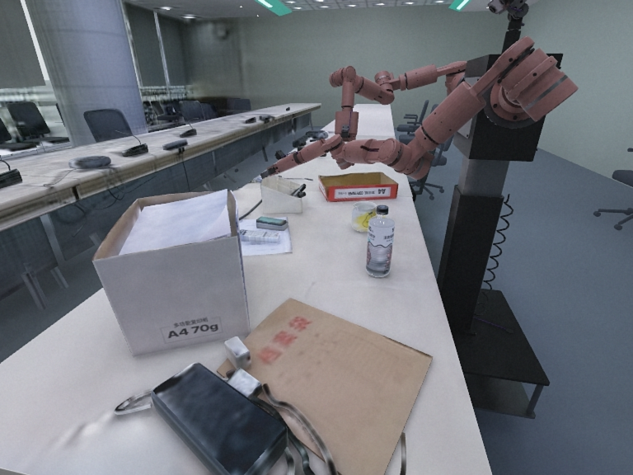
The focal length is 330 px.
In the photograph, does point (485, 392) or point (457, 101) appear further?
point (485, 392)

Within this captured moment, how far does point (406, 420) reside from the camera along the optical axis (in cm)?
50.5

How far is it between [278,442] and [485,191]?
100.3 centimetres

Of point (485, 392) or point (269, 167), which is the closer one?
point (269, 167)

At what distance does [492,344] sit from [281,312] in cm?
96.6

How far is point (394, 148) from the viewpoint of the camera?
796 millimetres

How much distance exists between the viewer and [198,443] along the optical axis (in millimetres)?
435

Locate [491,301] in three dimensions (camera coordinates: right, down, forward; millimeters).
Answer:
(820, 299, 1525)

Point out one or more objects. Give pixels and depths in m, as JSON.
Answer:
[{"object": "small white block", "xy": [243, 356], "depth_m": 0.582}, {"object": "black rectangular box", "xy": [214, 432], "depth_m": 0.448}, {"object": "clear water bottle", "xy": [378, 225], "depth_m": 0.820}, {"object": "cardboard tray", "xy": [353, 183], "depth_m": 1.667}, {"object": "small white open box", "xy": [272, 200], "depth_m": 1.299}, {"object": "white cardboard paper box", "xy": [186, 310], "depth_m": 0.616}]

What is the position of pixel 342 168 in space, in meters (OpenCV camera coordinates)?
(0.084, -0.223, 1.057)

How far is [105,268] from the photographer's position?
53.7 centimetres

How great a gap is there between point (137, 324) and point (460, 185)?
42.48 inches

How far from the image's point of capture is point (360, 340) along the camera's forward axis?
26.01 inches

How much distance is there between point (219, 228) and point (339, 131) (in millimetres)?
775

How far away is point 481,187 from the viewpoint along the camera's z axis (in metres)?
1.09

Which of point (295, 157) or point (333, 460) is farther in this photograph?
point (295, 157)

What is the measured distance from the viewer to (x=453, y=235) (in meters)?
1.18

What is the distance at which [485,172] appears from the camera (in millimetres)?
1074
